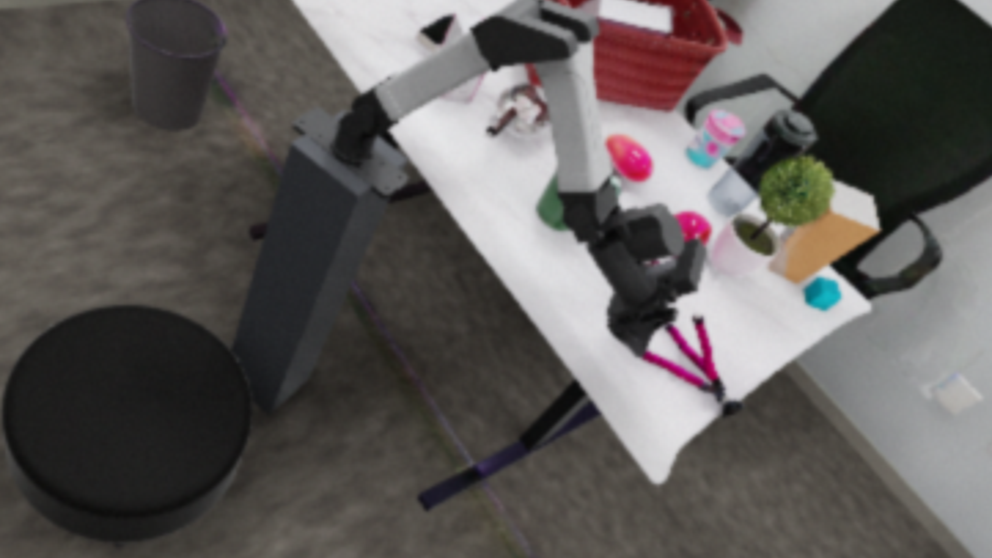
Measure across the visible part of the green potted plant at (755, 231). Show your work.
Actual size ≈ 23.1 cm
Opposite edges: (717, 270), (819, 168)
Size in the image = √((819 − 717)² + (270 − 168)²) = 144 px
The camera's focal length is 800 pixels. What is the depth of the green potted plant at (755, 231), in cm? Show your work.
Distance = focal length × actual size / size in the image = 800 × 23.1 / 144 = 128.3 cm
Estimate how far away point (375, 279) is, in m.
2.124
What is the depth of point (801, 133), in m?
1.362
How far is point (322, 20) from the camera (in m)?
1.494
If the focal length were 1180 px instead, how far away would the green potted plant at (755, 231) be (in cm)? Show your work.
Distance = focal length × actual size / size in the image = 1180 × 23.1 / 144 = 189.3 cm
